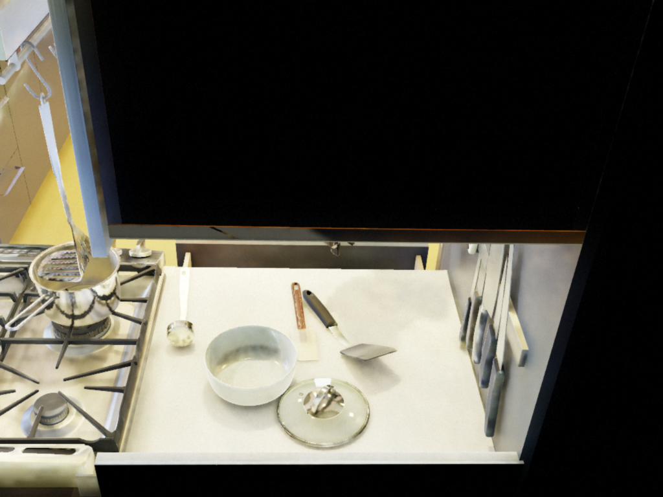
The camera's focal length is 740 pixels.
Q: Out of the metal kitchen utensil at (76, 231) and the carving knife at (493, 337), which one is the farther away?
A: The carving knife.
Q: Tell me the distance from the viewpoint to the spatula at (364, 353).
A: 1.48 metres.
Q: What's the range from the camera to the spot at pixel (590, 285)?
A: 1.02 metres.
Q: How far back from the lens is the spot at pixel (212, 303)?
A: 1.64 metres.
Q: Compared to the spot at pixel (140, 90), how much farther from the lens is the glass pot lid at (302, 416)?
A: 0.56 metres.
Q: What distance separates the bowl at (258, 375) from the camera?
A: 1.47 metres.
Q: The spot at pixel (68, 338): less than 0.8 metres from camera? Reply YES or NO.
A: NO.
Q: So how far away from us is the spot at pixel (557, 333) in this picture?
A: 1.04 metres.
